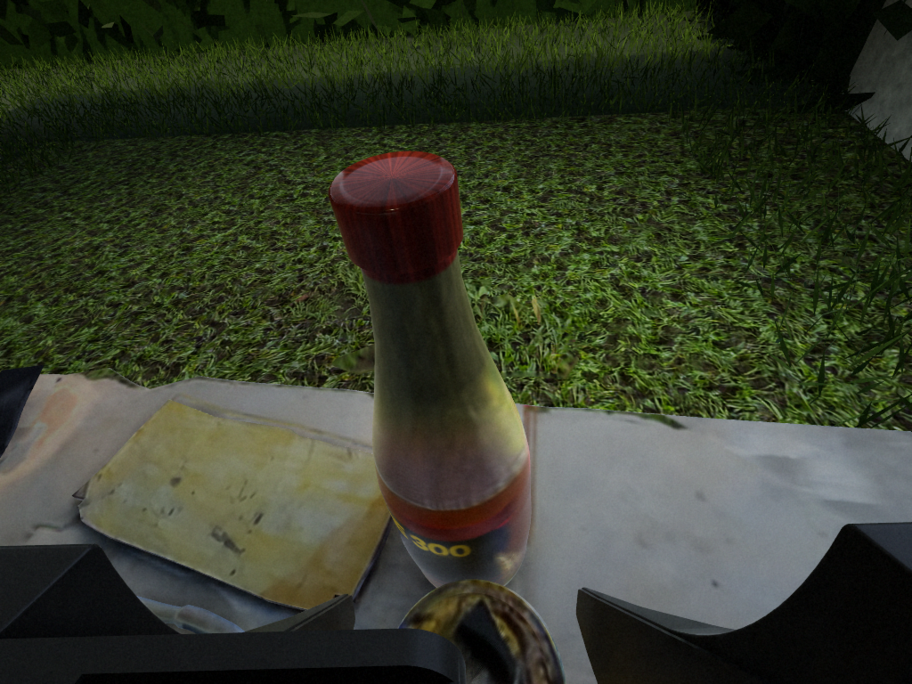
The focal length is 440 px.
Is the yellowed board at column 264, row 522 inside 0.07 meters of the manipulator's finger tips?
No

Point column 175, row 588 is how far from the camera?
0.242 meters

Say whether point column 725, row 549 is less than 0.1 meters from the pincer tips.
No

Would you say point column 287, row 520 is less than 0.2 meters from the gripper's fingertips?
Yes

Does point column 175, row 588 lie on the left-hand or right-hand side of the gripper?
Left

